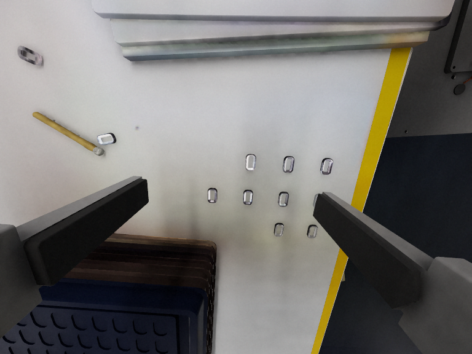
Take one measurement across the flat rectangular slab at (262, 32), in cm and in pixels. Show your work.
Physical span ≈ 22.3 cm
Endpoints: (114, 40), (448, 23)
Span in the image = √((448 − 114)² + (40 − 23)²) = 334 px
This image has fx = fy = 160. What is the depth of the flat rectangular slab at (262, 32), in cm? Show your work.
Distance = focal length × physical span / span in the image = 160 × 22.3 / 334 = 10.7 cm
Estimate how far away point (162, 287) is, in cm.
12.5
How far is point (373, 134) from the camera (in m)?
0.143
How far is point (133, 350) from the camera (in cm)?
13.3
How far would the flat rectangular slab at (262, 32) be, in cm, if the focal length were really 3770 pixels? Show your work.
Distance = focal length × physical span / span in the image = 3770 × 22.3 / 334 = 251.7 cm
